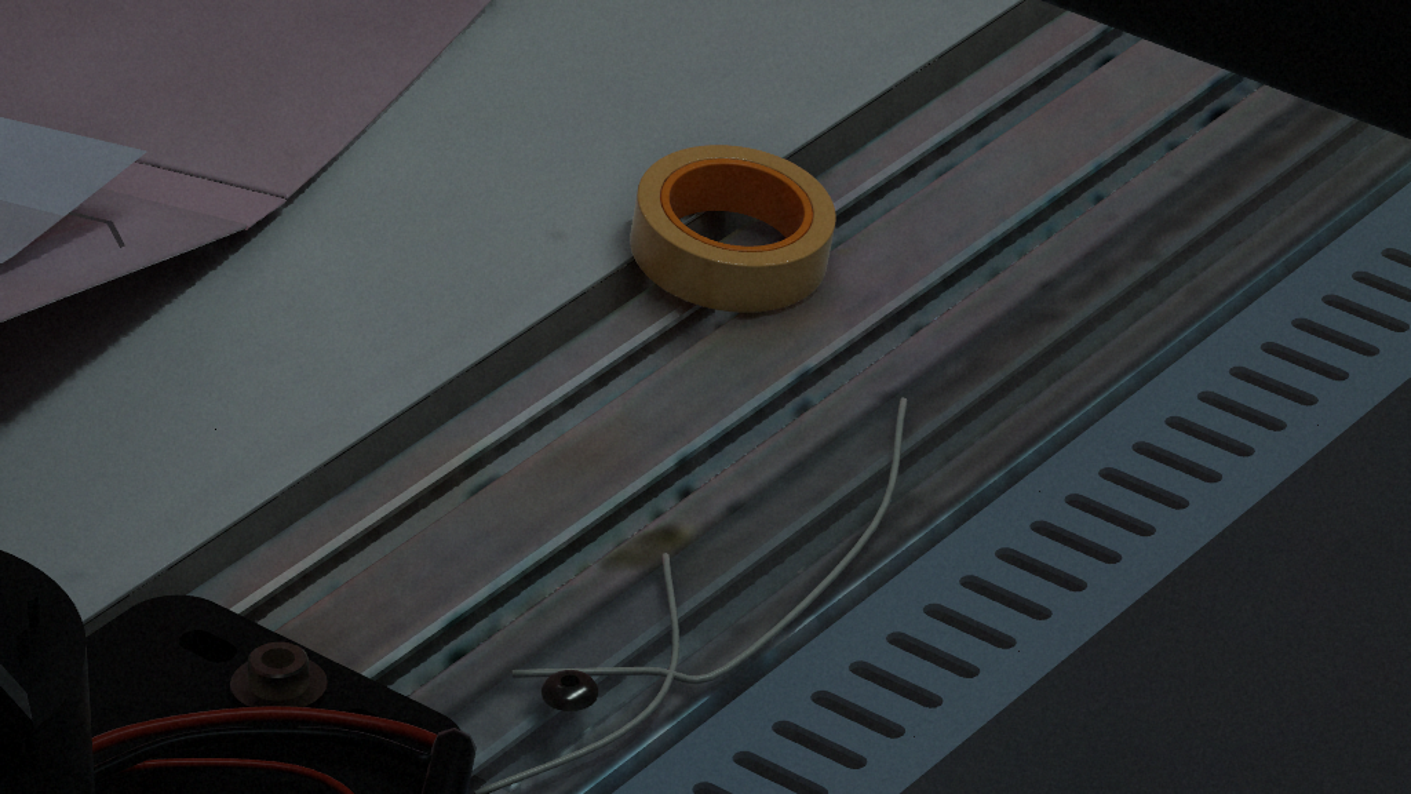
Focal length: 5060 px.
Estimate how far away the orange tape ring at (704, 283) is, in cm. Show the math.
Physical span: about 3.8 cm
Edge pixels: (633, 210), (830, 247)
Span in the image = sqrt((830 - 633)^2 + (247 - 210)^2) = 200 px
Distance from the camera = focal length * physical span / span in the image = 5060 * 3.8 / 200 = 96.1 cm
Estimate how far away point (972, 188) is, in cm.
100.3
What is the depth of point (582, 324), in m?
0.965
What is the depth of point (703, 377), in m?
0.944
